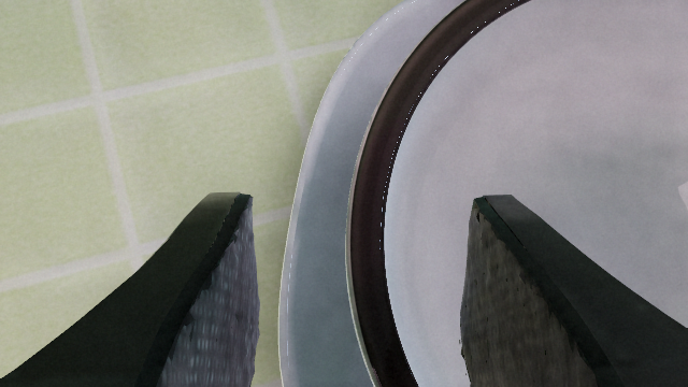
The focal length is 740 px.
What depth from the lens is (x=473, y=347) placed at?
3.85 inches

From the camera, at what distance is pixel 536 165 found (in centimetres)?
16.7

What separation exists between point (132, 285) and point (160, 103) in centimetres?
11.7

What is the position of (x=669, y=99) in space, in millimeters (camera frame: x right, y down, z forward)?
(71, -21, 162)

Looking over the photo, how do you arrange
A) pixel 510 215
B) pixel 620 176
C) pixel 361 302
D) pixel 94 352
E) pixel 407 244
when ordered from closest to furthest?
pixel 94 352
pixel 510 215
pixel 361 302
pixel 407 244
pixel 620 176

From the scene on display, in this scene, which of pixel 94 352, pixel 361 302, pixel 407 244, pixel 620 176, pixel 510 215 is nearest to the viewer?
pixel 94 352

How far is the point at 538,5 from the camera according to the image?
0.450 ft

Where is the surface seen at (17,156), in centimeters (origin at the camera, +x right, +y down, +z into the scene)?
(-7.8, -0.9, 17.6)

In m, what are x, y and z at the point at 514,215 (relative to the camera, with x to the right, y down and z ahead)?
(0.021, 0.003, 0.089)

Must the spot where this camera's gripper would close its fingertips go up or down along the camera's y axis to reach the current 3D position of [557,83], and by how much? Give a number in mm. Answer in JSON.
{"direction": "up", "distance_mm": 32}

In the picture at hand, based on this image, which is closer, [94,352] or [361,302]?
[94,352]

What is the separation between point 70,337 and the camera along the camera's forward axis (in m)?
0.064

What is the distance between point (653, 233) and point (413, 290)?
0.201ft

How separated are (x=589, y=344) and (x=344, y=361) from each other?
0.098m

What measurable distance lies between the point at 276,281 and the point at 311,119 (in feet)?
0.136

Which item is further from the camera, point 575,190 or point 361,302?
point 575,190

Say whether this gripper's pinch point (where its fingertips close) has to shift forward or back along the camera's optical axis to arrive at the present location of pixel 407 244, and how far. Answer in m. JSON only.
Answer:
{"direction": "forward", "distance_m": 0.046}

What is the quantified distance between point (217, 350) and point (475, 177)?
0.095 metres

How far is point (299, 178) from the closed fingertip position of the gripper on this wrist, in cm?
5.2

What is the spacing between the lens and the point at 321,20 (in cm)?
19.3

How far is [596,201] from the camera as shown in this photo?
170 mm

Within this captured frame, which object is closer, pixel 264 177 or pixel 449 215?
pixel 449 215

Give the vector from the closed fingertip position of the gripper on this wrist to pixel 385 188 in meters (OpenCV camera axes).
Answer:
(0.004, -0.008, 0.019)

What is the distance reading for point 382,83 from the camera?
6.47 inches

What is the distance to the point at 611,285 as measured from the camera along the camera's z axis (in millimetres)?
73

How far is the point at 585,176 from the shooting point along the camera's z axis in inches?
6.68

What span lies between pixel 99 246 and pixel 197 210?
0.093 m
